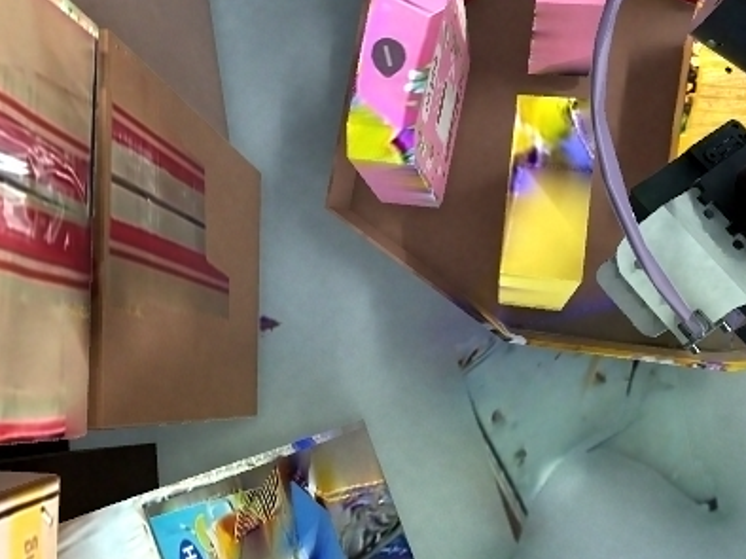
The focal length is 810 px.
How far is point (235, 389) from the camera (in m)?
0.650
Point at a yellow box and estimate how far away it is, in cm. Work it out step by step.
Location: (550, 186)
Opposite edges: (507, 198), (588, 206)
Size in the image = sqrt((588 - 507)**2 + (206 - 198)**2) = 81 px
Physical size ~ 4.6 cm
Depth = focal length * physical size / size in the image = 810 * 4.6 / 81 = 46.0 cm
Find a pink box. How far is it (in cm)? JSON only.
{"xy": [409, 29], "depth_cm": 50.8}
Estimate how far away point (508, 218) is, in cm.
47.8
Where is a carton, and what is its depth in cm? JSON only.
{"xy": [150, 319], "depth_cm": 49.6}
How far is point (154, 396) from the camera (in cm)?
49.9
